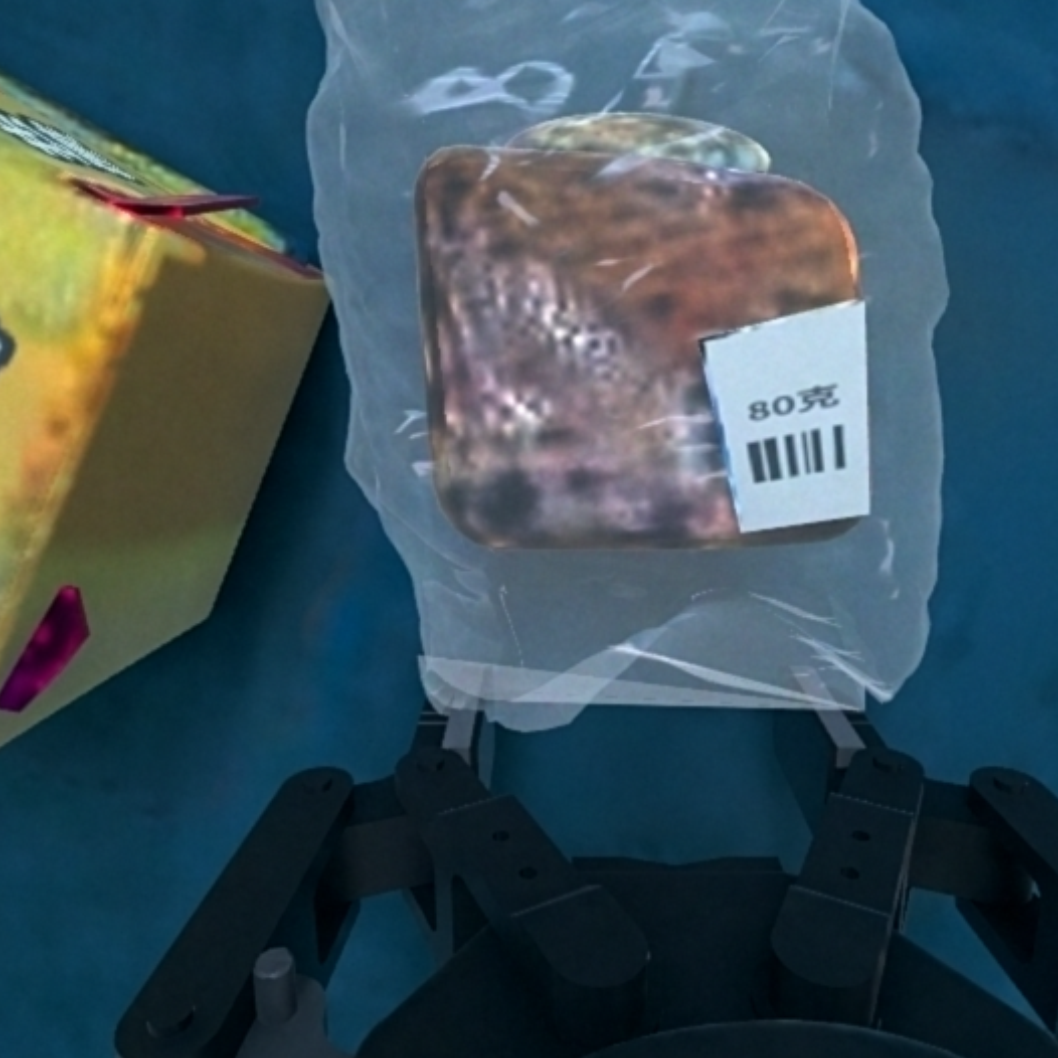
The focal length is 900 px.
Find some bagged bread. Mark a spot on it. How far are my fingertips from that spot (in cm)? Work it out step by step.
Where the fingertips would meet: at (635, 708), depth ≈ 20.0 cm
Bagged bread: at (682, 65), depth ≈ 12.8 cm
Forward = object depth - fingertip depth = 12.8 - 20.0 = -7.2 cm
Right of the fingertips ≈ 0.0 cm
Down from the fingertips ≈ -11.0 cm
Total distance = sqrt(forward^2 + right^2 + down^2) = sqrt((-7.2)^2 + 0.0^2 + (-11.0)^2) = 13.1 cm
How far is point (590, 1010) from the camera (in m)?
0.099
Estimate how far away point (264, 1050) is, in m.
0.108
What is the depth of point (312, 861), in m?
0.131
